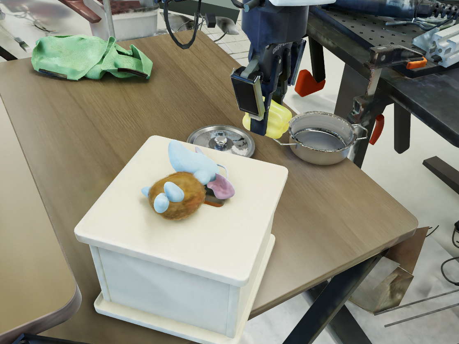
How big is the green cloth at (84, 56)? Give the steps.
True size ≈ 18.6 cm
Edge pixels: (31, 58), (146, 55)
Size in pixels = √((146 − 31)² + (58 − 55)²) = 115 px
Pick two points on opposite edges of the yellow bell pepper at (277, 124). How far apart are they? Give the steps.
True size ≈ 4.3 cm
Edge pixels: (274, 138), (282, 105)
Size in pixels = √((282 − 274)² + (138 − 105)²) = 34 px
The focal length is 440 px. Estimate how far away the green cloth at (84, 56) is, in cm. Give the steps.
Depth = focal length × true size / size in pixels = 440 × 18.6 / 115 = 71.2 cm
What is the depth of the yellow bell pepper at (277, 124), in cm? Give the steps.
Depth = focal length × true size / size in pixels = 440 × 4.3 / 34 = 55.6 cm
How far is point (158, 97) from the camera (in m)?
0.713
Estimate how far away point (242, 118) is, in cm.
68.8
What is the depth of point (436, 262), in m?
1.428
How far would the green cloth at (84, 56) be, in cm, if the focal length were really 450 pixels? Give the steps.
Depth = focal length × true size / size in pixels = 450 × 18.6 / 115 = 72.8 cm
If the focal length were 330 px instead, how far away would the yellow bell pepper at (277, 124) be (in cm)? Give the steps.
Depth = focal length × true size / size in pixels = 330 × 4.3 / 34 = 41.7 cm
